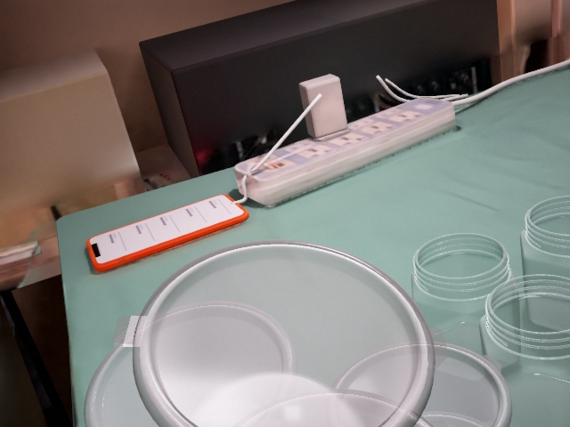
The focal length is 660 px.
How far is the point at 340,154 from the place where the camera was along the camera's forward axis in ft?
2.208

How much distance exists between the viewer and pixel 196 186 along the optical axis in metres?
0.743

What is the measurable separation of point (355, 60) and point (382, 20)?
58 mm

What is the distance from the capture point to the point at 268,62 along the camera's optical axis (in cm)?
78.2

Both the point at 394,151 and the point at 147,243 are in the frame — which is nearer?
the point at 147,243

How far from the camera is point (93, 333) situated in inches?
20.09

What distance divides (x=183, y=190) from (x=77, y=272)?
17.2cm

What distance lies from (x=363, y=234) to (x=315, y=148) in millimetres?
155

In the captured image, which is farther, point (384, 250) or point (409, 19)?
point (409, 19)

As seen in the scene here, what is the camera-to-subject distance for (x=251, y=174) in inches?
25.80

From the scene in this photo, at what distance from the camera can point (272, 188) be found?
2.120 ft

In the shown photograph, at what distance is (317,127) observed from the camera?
2.308 feet

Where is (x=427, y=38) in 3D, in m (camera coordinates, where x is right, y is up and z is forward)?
(0.182, 0.224, 0.841)

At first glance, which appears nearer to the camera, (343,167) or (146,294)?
(146,294)

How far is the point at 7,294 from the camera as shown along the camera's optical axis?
1.649 m

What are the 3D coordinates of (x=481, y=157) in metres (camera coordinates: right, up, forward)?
(0.196, 0.056, 0.655)

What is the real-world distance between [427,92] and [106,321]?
540 millimetres

